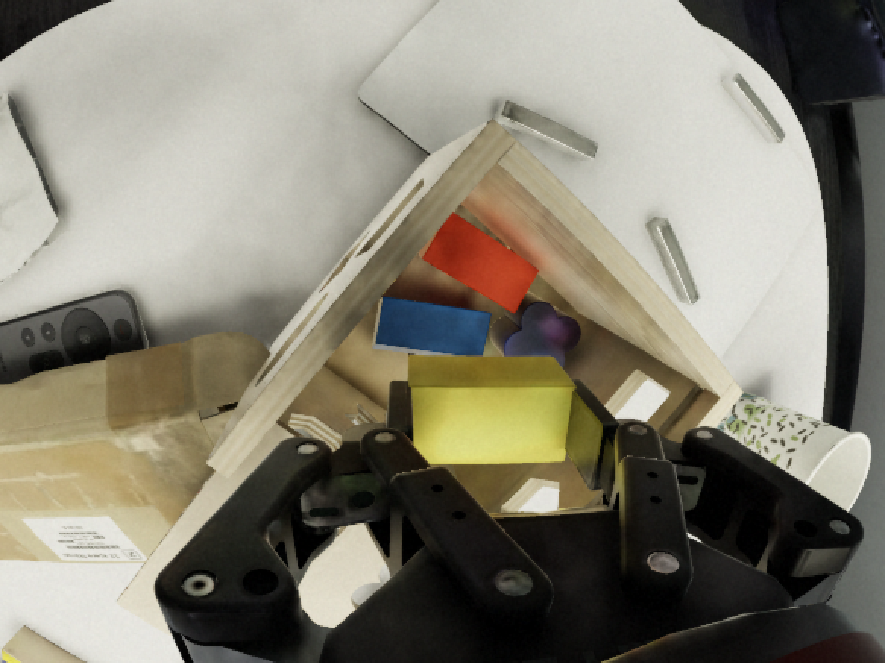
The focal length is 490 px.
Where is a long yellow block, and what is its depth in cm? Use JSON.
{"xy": [475, 396], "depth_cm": 15.1}
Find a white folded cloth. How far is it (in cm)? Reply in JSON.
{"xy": [20, 217], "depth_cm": 23.9}
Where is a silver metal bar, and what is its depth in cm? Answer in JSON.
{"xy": [738, 84], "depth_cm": 24.5}
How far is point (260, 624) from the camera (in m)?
0.062
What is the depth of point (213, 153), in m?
0.255
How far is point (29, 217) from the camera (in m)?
0.239
